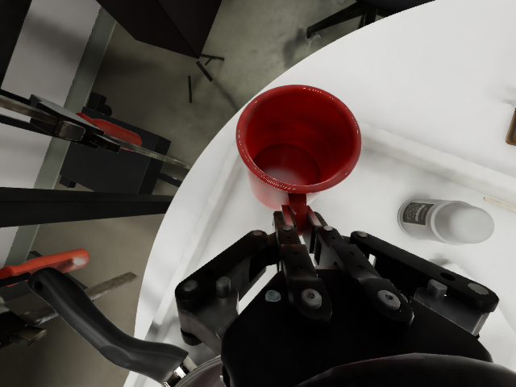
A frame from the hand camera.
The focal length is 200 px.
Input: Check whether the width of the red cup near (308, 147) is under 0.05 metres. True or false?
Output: false
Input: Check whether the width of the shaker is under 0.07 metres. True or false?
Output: true
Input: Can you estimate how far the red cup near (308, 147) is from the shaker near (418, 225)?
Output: That's roughly 0.128 metres.
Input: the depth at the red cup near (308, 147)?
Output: I'd estimate 0.222 metres.
